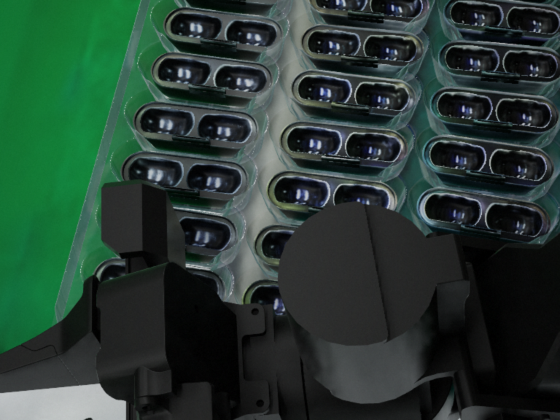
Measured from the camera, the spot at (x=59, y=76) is 73.4 centimeters away.
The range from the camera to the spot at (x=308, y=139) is 69.3 centimeters.
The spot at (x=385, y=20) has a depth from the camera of 72.1 centimeters.
